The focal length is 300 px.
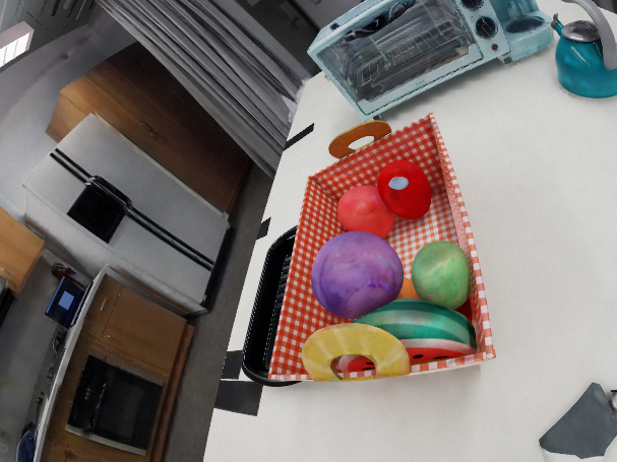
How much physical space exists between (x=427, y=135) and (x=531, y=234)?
0.516ft

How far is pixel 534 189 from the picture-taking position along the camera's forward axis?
0.847 ft

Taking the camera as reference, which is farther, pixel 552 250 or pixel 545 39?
pixel 545 39

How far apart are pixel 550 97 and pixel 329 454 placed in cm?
53.0

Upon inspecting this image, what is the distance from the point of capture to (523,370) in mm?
178

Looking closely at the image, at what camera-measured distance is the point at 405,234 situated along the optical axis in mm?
351

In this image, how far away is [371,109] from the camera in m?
0.512

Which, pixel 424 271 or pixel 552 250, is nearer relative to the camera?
pixel 424 271

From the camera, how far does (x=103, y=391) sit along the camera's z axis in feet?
4.287

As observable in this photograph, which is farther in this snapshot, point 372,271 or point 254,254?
point 254,254

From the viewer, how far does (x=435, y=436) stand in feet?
0.636

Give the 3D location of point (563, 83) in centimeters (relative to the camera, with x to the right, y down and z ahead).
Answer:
(36.2, -21.0, 27.2)

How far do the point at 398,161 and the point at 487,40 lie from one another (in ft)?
1.031

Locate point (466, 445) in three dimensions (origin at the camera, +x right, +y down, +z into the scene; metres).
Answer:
(0.128, 0.173, 0.172)

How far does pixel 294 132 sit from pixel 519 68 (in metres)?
0.637

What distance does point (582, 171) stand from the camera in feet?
0.720

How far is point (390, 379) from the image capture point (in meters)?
0.257

